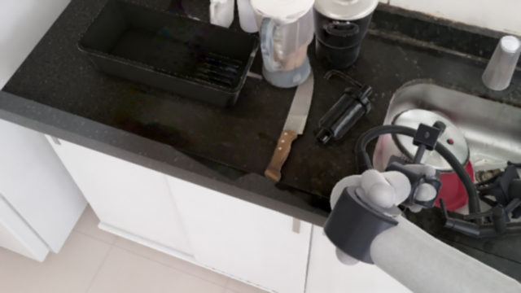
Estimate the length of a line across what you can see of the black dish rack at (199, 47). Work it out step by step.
Real size ≈ 39.2 cm
Opposite edges: (88, 27), (247, 74)
Size in pixels = √((247 − 88)² + (74 − 27)²) = 166 px
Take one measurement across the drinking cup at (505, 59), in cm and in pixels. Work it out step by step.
Real size ≈ 13.0 cm
Opposite edges: (491, 88), (516, 38)
Size in pixels = √((516 − 491)² + (88 − 38)²) = 56 px
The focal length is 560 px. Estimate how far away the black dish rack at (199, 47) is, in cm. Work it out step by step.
Depth = focal length × real size ÷ size in pixels = 560 × 39.2 ÷ 166 = 132.2 cm
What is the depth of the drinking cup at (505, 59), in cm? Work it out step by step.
Depth = focal length × real size ÷ size in pixels = 560 × 13.0 ÷ 56 = 130.0 cm
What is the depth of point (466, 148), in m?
1.315
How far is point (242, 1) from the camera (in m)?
1.320
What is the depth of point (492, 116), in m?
1.345
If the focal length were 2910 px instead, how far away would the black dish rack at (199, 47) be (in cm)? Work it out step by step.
Depth = focal length × real size ÷ size in pixels = 2910 × 39.2 ÷ 166 = 687.2 cm
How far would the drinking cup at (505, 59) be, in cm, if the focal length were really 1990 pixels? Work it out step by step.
Depth = focal length × real size ÷ size in pixels = 1990 × 13.0 ÷ 56 = 462.0 cm
